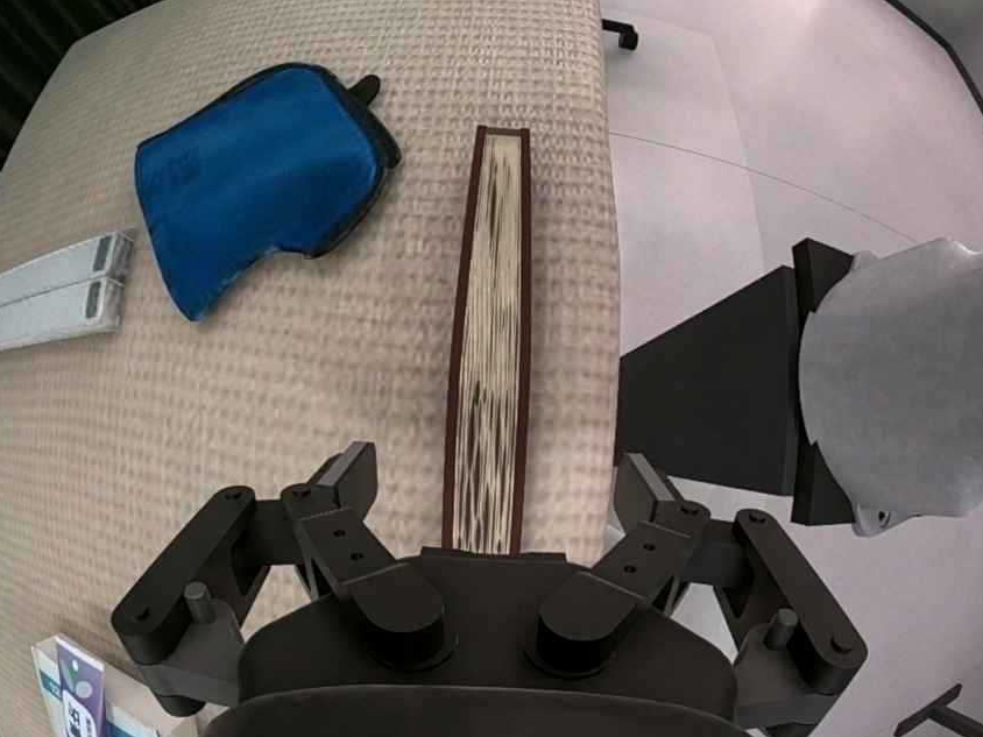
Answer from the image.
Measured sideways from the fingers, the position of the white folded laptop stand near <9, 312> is 362 mm to the left.
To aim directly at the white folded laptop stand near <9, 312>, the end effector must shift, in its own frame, up.
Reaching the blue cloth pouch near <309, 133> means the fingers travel 100 mm to the left, 150 mm up and 71 mm forward.
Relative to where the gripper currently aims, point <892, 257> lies 228 mm to the right and 97 mm up.
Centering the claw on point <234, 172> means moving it 139 mm to the left and 131 mm up.
